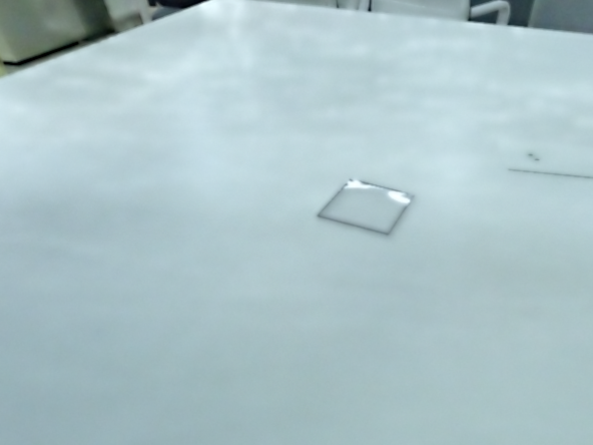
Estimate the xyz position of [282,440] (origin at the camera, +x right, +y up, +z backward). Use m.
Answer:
(-0.003, -0.080, -0.136)

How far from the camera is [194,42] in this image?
2.049ft

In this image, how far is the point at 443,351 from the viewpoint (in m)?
0.158

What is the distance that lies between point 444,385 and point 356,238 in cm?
10.9

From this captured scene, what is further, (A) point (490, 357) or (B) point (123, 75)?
(B) point (123, 75)

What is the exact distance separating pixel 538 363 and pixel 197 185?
23.7cm

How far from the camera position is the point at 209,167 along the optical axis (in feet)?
1.051

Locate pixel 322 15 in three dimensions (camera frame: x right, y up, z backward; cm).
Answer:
(7.1, 34.9, -80.5)

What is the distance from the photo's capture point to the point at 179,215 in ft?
0.881

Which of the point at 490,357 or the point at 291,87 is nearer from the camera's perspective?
the point at 490,357

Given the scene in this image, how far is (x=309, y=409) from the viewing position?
145 millimetres

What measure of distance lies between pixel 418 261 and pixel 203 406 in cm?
12.8

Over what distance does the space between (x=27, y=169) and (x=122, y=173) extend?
0.059 m

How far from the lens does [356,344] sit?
0.168 meters

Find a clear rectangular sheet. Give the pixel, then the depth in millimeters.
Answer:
(368, 212), 251 millimeters

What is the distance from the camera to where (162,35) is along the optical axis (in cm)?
65.4

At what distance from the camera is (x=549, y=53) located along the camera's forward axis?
602 millimetres
